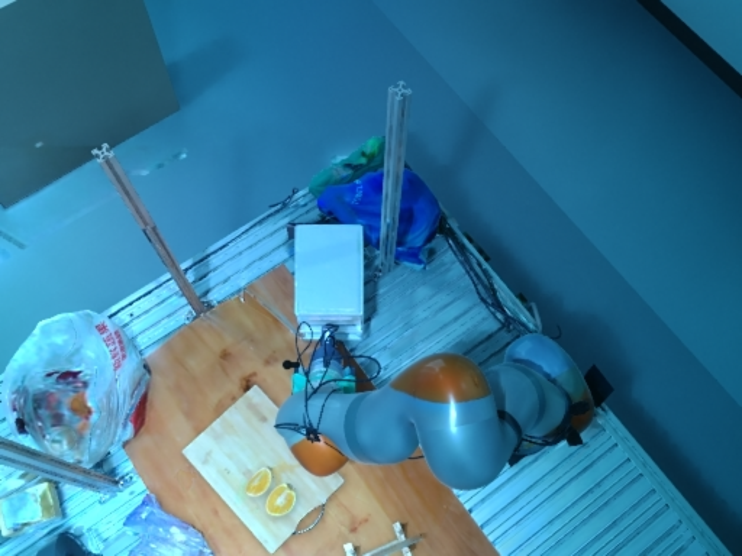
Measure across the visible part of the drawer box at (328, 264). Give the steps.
True span ≈ 25.3 cm
Endpoints: (328, 224), (328, 322)
Span in the image = 322 − 224 = 98 px
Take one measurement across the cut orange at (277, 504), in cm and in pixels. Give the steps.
True span ≈ 7.5 cm
Endpoints: (271, 515), (289, 487)
Span in the image = √((289 − 271)² + (515 − 487)²) = 33 px
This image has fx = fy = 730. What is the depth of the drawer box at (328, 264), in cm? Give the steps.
Depth = focal length × true span / span in the image = 730 × 25.3 / 98 = 188.5 cm
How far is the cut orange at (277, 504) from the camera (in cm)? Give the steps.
Depth = focal length × true span / span in the image = 730 × 7.5 / 33 = 165.9 cm
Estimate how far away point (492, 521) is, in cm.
174.7
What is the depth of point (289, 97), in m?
3.081
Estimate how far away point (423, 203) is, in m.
1.925
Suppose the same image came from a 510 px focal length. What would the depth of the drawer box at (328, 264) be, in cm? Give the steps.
Depth = focal length × true span / span in the image = 510 × 25.3 / 98 = 131.7 cm
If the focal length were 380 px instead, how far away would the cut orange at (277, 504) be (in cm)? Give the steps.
Depth = focal length × true span / span in the image = 380 × 7.5 / 33 = 86.4 cm
